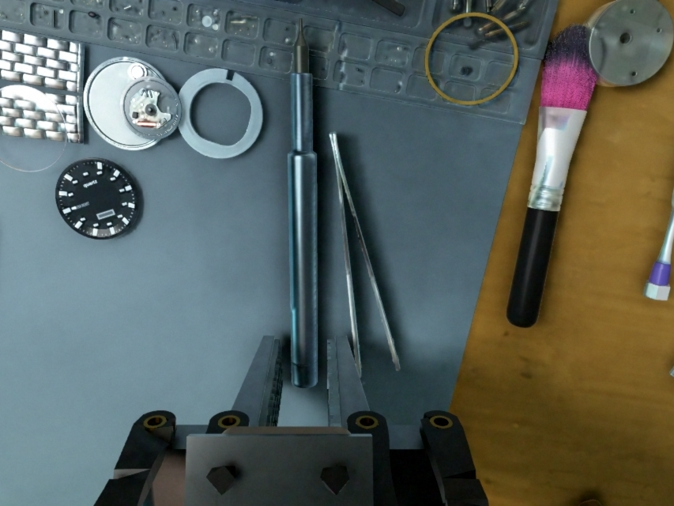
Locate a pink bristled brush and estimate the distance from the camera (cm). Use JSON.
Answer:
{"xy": [557, 118], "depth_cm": 19.2}

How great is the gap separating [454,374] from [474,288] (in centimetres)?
3.9

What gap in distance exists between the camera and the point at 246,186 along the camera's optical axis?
202 millimetres

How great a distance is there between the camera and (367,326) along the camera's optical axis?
0.220 m

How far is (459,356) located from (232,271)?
103 millimetres

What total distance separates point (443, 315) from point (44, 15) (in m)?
0.189

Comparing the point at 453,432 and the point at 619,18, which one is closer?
the point at 453,432

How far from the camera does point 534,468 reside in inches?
9.59

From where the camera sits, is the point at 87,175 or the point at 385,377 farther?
the point at 385,377

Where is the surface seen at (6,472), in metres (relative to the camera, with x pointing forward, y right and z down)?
(0.234, -0.151, 0.100)

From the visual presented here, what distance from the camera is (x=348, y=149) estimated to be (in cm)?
20.0

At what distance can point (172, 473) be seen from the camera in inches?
5.45

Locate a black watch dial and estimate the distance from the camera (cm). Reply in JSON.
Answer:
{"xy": [105, 205], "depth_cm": 20.0}

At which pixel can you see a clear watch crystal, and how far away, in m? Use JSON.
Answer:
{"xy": [37, 146], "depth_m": 0.190}

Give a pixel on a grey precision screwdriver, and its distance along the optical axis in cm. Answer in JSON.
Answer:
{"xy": [307, 262], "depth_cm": 20.0}

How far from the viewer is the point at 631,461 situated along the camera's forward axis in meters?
0.244

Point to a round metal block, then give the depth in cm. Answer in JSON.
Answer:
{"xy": [613, 47], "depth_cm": 18.4}

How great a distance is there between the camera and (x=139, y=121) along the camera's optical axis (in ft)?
0.618

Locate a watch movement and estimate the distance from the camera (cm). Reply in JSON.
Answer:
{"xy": [160, 116], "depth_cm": 18.8}

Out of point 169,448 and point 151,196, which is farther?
point 151,196

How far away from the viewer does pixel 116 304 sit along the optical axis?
213 mm

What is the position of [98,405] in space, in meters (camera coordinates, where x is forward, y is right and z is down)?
(0.226, -0.105, 0.067)

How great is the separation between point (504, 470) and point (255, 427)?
191 mm
